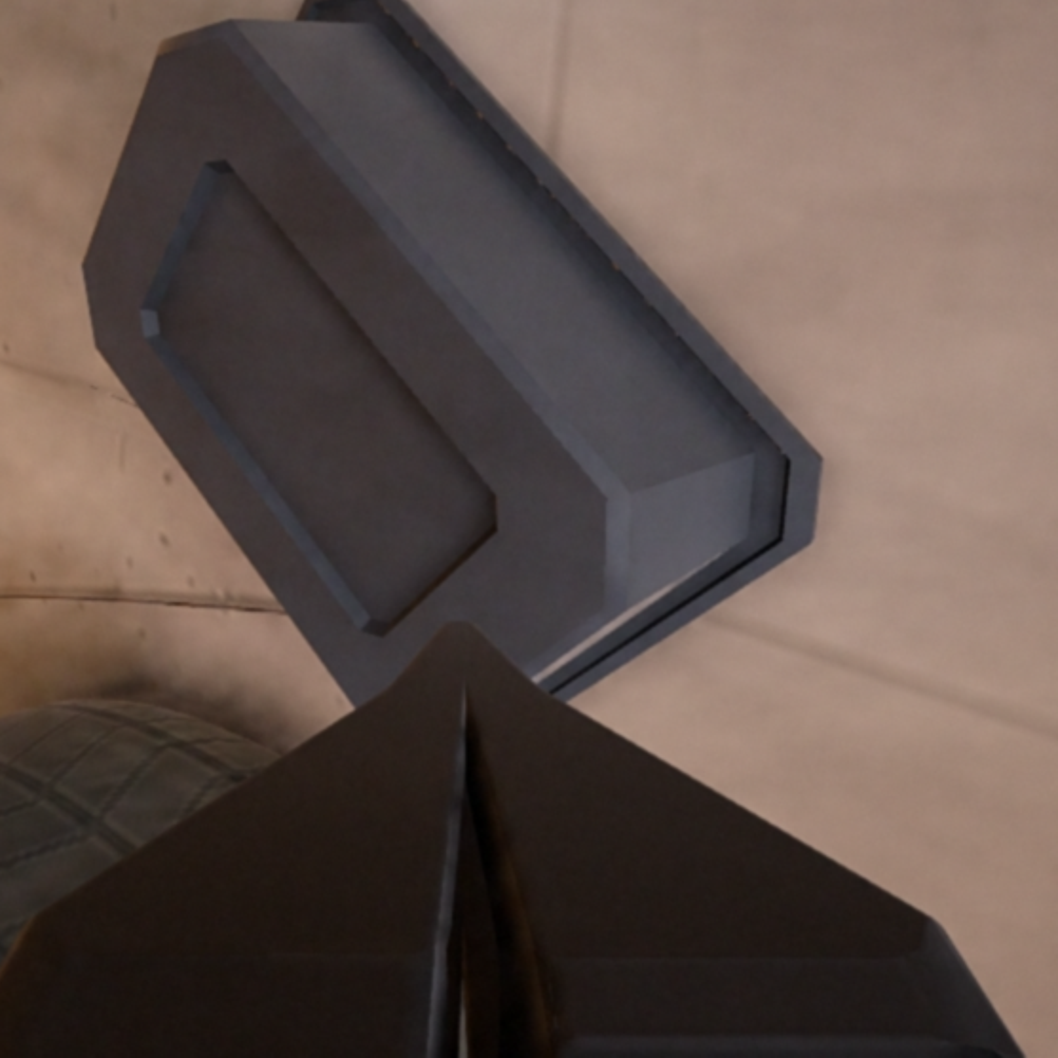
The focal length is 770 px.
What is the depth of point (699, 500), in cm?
15.6
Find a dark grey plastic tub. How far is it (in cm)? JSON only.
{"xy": [378, 274], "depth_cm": 15.2}
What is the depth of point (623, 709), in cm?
21.6
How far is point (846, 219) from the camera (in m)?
0.15
